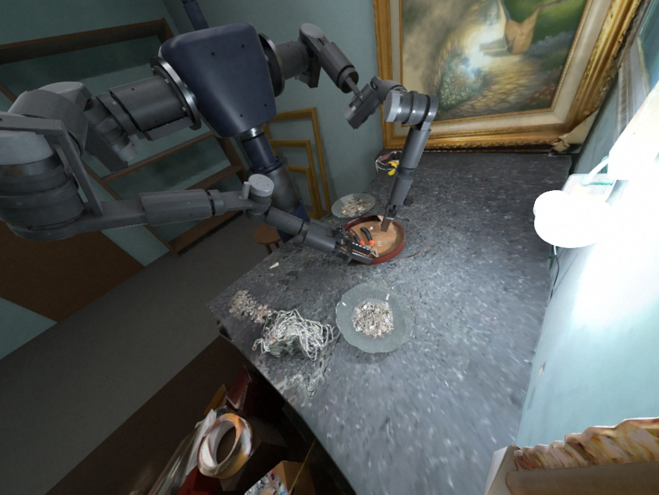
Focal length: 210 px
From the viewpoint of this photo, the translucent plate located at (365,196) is 91.0 cm away.
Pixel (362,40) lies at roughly 109.4 cm from the camera.
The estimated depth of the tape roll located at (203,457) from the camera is 42.7 cm.
